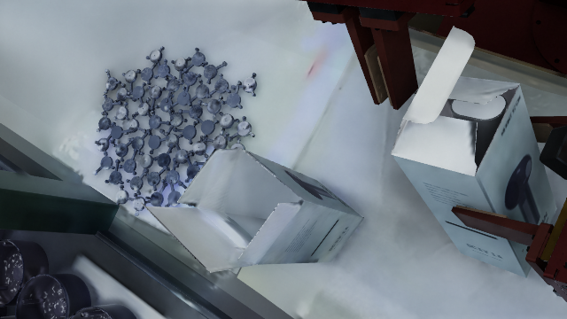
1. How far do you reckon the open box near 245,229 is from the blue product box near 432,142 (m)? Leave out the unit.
0.185
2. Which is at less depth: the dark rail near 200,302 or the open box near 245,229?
open box
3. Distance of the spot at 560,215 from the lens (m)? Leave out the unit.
0.294
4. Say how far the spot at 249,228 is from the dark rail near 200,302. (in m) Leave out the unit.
0.172
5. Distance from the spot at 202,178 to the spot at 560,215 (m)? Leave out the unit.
0.239
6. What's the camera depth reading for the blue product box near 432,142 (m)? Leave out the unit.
0.321
